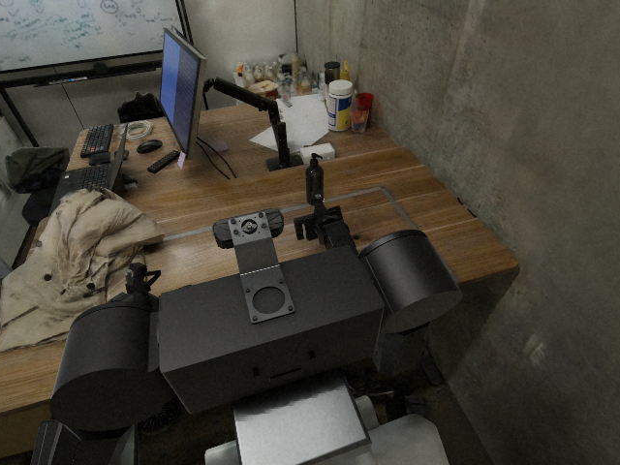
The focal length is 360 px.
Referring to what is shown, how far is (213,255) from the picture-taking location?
115.6 centimetres

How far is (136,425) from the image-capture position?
5.167 ft

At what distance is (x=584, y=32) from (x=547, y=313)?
0.715 m

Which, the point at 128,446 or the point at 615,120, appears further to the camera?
the point at 128,446

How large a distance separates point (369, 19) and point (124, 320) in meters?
1.752

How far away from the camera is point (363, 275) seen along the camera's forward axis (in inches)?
18.24

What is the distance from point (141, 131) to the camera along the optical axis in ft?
6.058

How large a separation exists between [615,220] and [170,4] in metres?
2.529

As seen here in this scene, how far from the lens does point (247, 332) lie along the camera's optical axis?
0.407 metres

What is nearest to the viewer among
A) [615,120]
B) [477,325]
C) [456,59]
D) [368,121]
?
[615,120]

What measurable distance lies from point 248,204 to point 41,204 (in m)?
1.388

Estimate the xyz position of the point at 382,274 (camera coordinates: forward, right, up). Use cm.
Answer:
(48.6, 9.6, -5.7)

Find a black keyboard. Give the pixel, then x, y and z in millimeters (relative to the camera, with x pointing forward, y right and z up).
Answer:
(101, 137), at (1765, -1033, 471)

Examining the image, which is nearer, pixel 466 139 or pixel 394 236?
pixel 394 236

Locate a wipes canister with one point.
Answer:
(335, 110)

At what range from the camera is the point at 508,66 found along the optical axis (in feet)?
3.292

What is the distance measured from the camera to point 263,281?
456 mm

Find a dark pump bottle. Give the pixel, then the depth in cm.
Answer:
[312,174], 122.5 cm

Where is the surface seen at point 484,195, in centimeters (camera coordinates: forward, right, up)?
(120.0, 57.1, 12.1)

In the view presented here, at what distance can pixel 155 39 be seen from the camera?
2.329 meters
